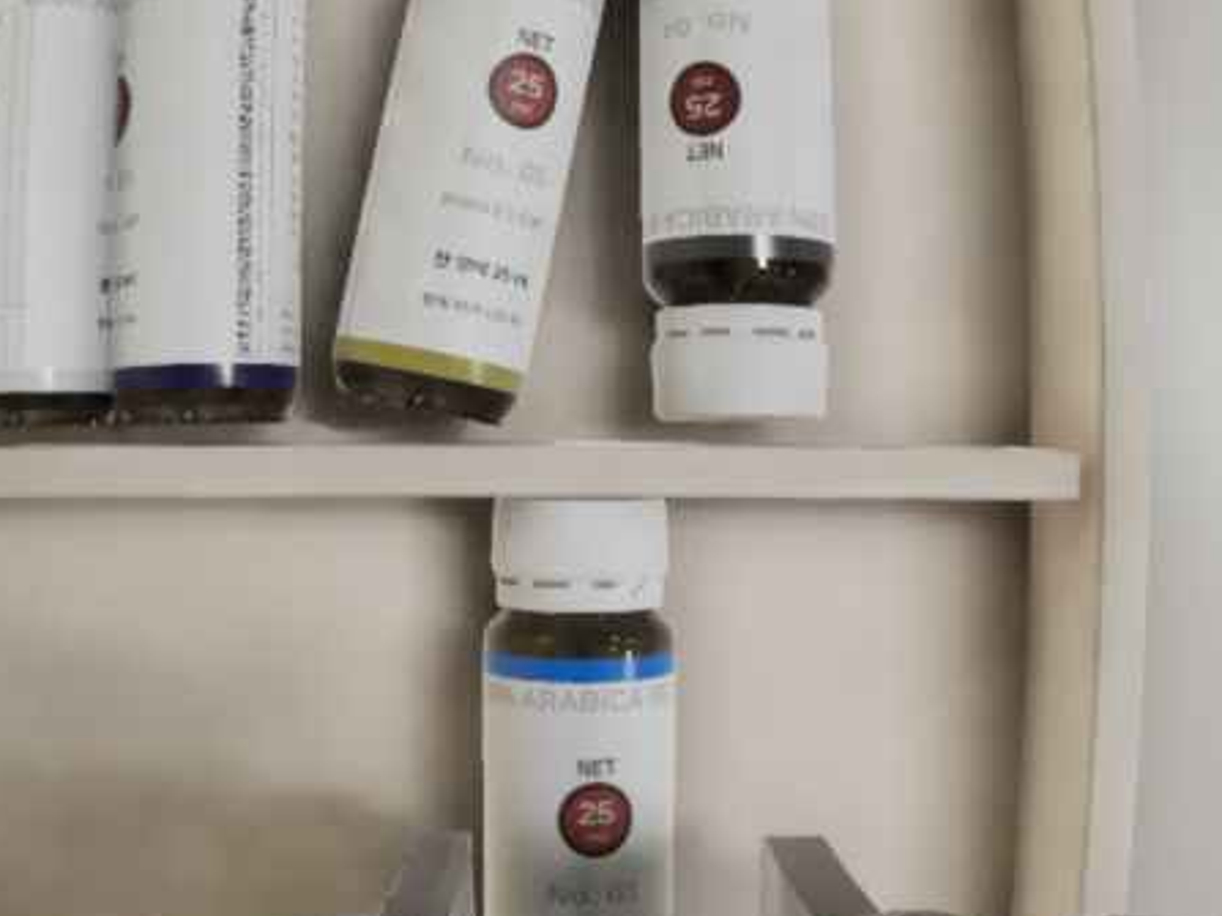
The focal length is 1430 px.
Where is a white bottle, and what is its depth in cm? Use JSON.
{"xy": [553, 829], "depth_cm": 17.0}
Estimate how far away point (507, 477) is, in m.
0.167
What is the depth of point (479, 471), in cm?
16.7
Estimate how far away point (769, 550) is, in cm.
19.2
